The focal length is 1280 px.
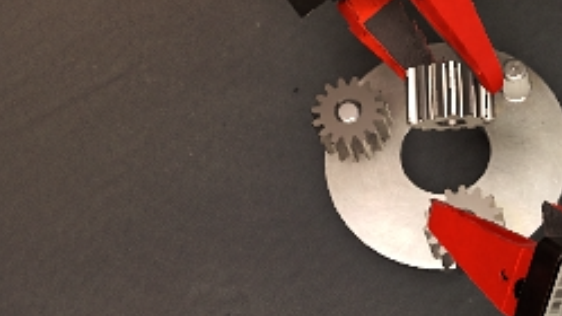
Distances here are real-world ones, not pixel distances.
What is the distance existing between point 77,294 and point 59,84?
13.8 centimetres

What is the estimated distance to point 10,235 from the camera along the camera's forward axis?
764 mm

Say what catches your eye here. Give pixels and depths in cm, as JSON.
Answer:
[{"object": "gear", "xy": [450, 89], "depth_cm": 59.4}]

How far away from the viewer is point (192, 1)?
0.798m

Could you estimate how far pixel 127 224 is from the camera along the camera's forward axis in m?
0.749

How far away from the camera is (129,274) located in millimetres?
737

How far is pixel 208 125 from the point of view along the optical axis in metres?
0.762

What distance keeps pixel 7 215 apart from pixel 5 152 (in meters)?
0.042

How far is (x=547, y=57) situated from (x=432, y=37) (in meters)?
0.068

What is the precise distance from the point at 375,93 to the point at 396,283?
10.5 cm

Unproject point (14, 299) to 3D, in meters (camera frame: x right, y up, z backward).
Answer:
(-0.156, -0.083, -0.747)

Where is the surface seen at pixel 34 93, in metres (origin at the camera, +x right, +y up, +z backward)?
(-0.153, 0.040, -0.798)

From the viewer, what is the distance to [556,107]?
709 millimetres

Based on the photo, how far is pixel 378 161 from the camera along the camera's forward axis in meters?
0.720

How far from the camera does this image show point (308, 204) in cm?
72.8
